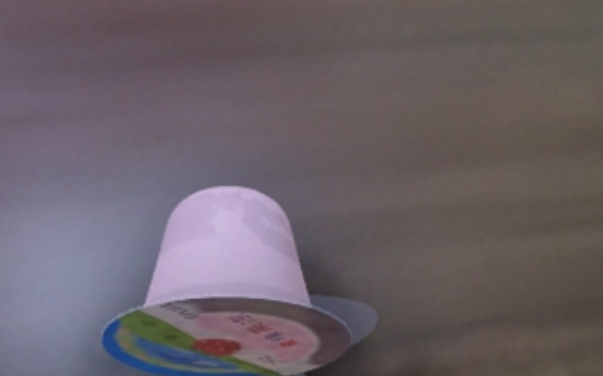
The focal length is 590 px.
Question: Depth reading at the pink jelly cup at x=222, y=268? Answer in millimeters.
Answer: Depth: 106mm.

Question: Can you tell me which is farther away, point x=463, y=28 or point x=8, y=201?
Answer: Point x=463, y=28, I'd say.

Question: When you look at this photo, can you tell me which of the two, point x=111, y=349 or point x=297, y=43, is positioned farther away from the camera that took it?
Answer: Point x=297, y=43, I'd say.

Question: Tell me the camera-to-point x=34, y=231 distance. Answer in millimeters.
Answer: Depth: 135mm.

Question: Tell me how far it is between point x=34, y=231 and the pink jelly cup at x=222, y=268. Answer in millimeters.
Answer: It's about 57mm.

